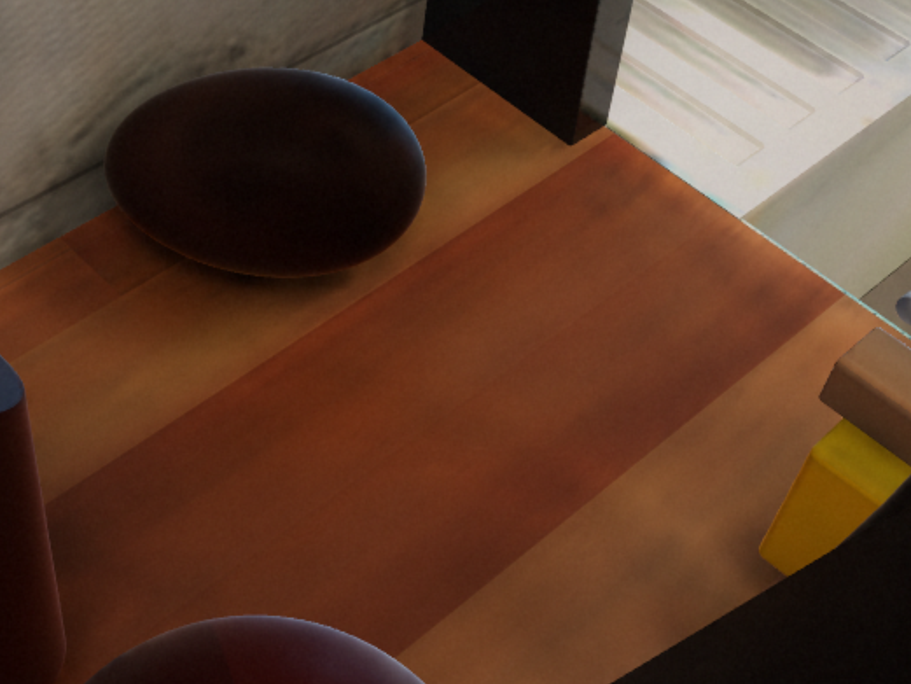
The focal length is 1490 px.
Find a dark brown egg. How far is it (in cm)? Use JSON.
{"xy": [343, 168], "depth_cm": 26.1}
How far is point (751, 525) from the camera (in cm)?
25.7
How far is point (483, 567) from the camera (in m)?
0.250
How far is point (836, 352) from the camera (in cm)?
28.3
